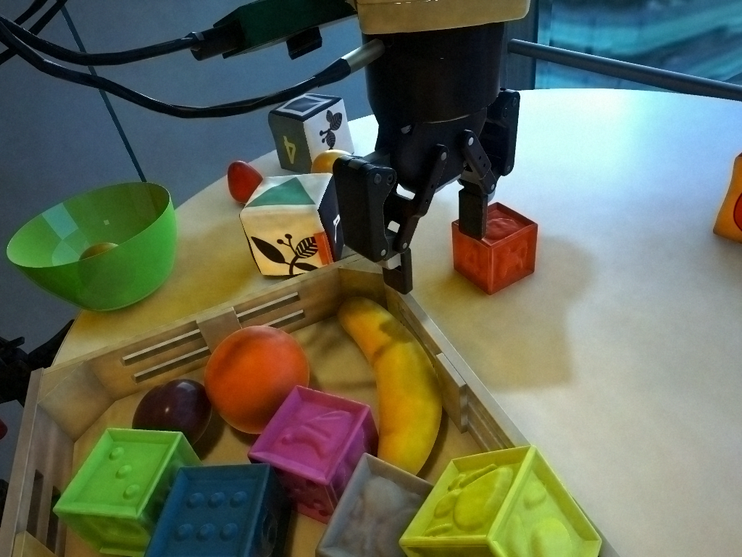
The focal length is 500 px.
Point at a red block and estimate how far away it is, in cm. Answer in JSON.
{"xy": [513, 232], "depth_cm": 42.9}
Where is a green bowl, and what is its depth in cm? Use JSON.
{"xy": [132, 221], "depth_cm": 55.9}
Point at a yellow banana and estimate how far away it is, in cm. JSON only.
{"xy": [398, 366], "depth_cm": 33.2}
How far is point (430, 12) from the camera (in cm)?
18.3
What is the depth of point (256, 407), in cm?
31.9
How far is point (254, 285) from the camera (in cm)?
50.7
